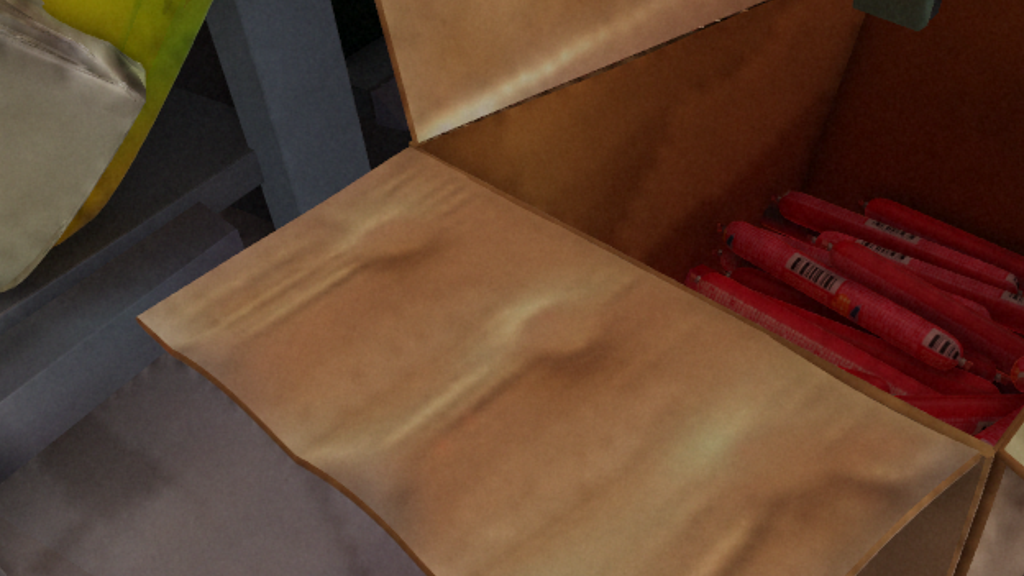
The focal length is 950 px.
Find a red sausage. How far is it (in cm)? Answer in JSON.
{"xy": [916, 294], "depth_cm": 45.6}
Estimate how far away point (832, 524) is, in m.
0.210
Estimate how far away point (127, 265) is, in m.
0.470
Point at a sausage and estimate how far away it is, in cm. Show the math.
Location: (785, 258)
Edge pixels: (717, 226), (971, 366)
Size in the image = √((971 − 717)² + (366 − 226)²) = 290 px
True size ≈ 14.9 cm
Depth = focal length × true size / size in the image = 950 × 14.9 / 290 = 48.8 cm
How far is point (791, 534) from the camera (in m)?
0.208
